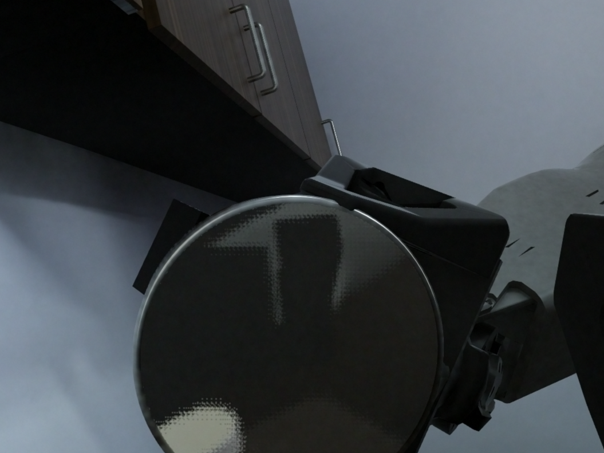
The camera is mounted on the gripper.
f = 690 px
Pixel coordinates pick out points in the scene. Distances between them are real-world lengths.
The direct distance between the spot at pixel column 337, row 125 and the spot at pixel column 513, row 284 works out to 172.9 centimeters.
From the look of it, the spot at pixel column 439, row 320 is 17.4 centimeters from the camera.
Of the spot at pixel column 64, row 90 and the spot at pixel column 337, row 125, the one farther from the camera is the spot at pixel column 337, row 125.
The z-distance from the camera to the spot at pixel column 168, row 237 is 29.1 centimeters.
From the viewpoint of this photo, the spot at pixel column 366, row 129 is 203.1 centimeters away.
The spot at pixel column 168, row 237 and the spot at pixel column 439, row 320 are 15.0 centimeters apart.
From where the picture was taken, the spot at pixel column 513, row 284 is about 35.3 centimeters away.
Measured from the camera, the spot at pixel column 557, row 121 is 191.8 centimeters away.
